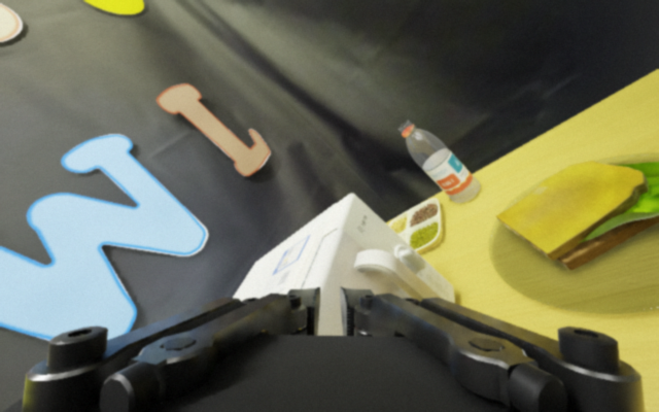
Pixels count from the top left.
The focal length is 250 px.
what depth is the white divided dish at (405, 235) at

24.2 inches

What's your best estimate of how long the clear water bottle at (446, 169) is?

8.7 inches

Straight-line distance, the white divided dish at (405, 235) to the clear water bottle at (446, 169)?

7.4 inches

